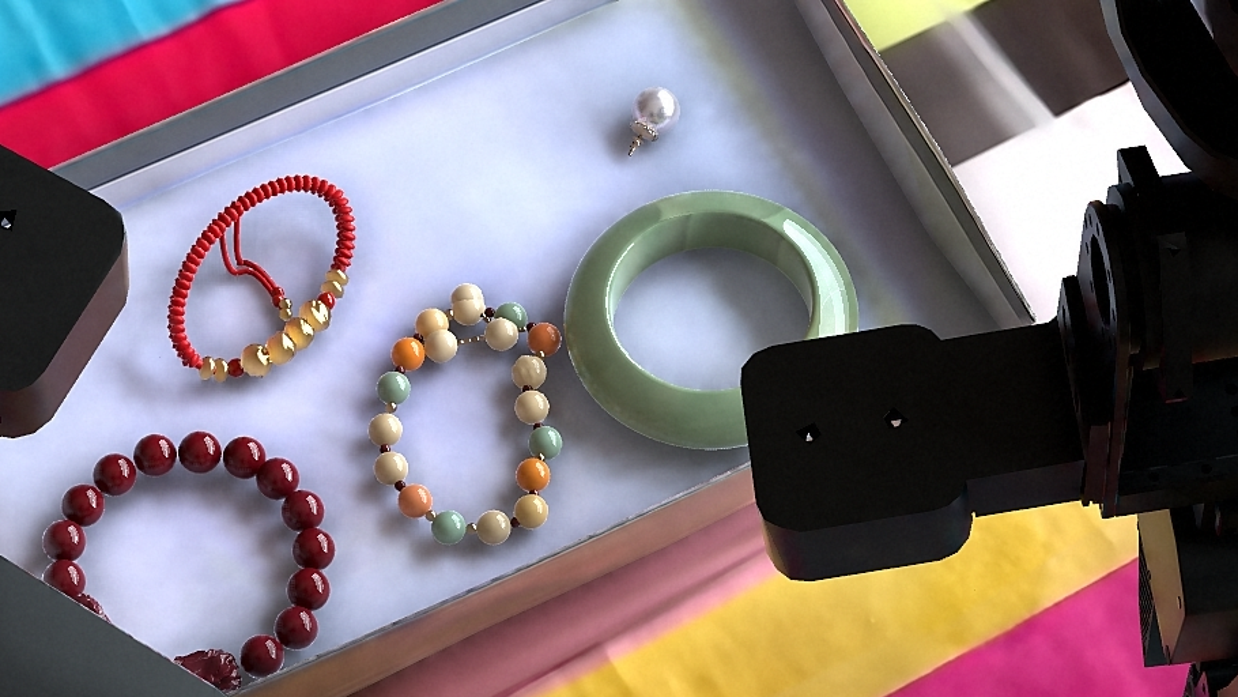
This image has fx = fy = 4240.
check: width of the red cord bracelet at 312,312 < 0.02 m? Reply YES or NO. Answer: NO
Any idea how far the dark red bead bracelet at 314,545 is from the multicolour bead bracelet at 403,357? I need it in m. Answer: 0.07
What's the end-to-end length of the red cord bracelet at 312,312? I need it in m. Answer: 0.07
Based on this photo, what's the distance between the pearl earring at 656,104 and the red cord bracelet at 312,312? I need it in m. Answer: 0.12
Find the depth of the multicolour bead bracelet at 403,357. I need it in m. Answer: 1.21
